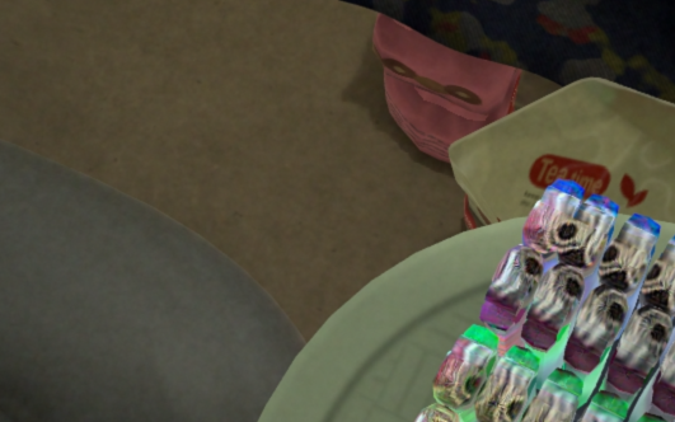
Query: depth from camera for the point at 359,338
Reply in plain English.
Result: I'd estimate 365mm.
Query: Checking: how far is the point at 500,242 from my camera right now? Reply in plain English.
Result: Approximately 370mm.
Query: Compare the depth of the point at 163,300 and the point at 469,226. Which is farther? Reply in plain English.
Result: The point at 469,226 is the more distant one.
